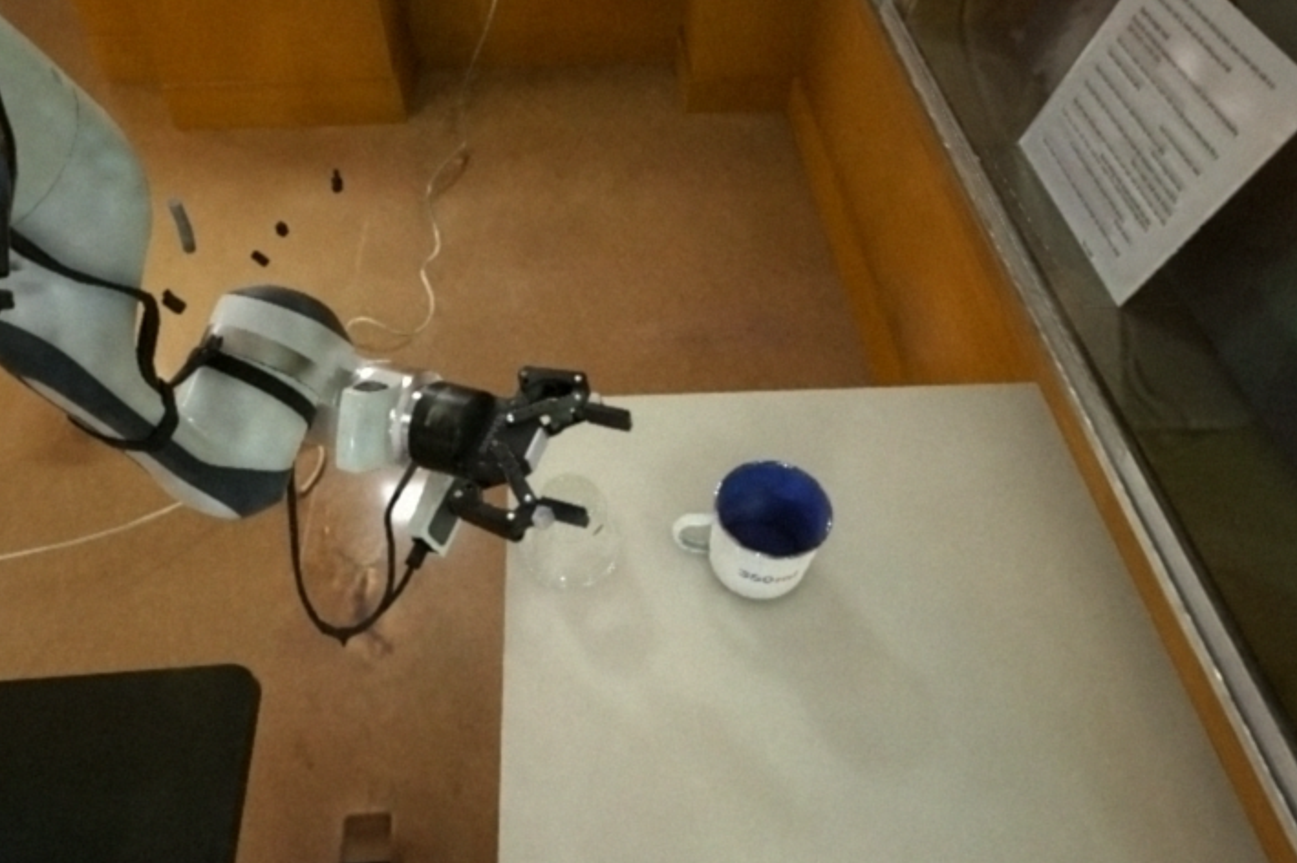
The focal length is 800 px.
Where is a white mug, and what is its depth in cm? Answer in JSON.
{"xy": [776, 500], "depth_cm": 73.3}
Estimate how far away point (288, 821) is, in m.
1.343
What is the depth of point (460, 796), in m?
1.361
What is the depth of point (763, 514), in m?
0.755
